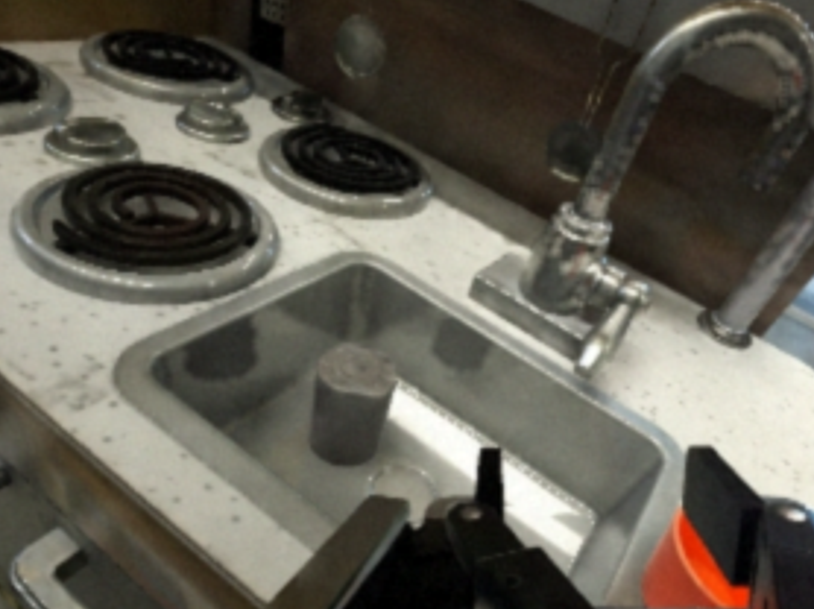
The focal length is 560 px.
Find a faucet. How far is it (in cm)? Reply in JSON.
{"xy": [730, 30], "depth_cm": 25.6}
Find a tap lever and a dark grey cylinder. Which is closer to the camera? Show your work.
Tap lever: at (633, 303), depth ≈ 32.8 cm
Dark grey cylinder: at (367, 399), depth ≈ 29.4 cm
Depths: 29.4 < 32.8
Closer: dark grey cylinder
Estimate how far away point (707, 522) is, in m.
0.146
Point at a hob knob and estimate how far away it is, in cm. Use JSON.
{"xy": [71, 136], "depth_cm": 35.3}
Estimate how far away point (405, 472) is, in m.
0.342
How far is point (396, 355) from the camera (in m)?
0.387
